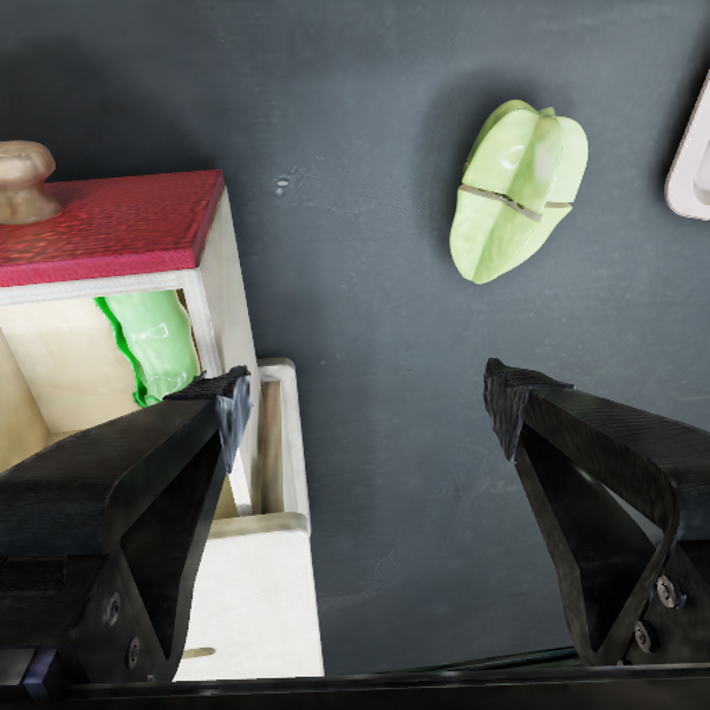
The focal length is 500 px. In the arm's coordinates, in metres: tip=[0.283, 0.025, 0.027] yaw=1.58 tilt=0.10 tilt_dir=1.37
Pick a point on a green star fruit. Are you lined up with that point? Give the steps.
Green star fruit: pixel (506, 156)
Where the gripper would land: (332, 240)
Offset right in the image ≈ 0.064 m
Offset up in the image ≈ 0.043 m
Image right, in the arm's axes = (cos(yaw), sin(yaw)) = (cos(1.58), sin(1.58)) = (-0.009, 1.000)
Image up, in the arm's axes = (-sin(yaw), cos(yaw)) = (-1.000, -0.009)
Move = offset right × image right + offset up × image up = 0.064 × (-0.009, 1.000) + 0.043 × (-1.000, -0.009) = (-0.044, 0.064) m
Target = tip + move = (0.283, 0.025) + (-0.044, 0.064) = (0.239, 0.089) m
Distance to move = √((-0.044)² + 0.064²) = 0.078 m
Lined up (within 0.02 m)? 0.078 ≥ 0.02, so no
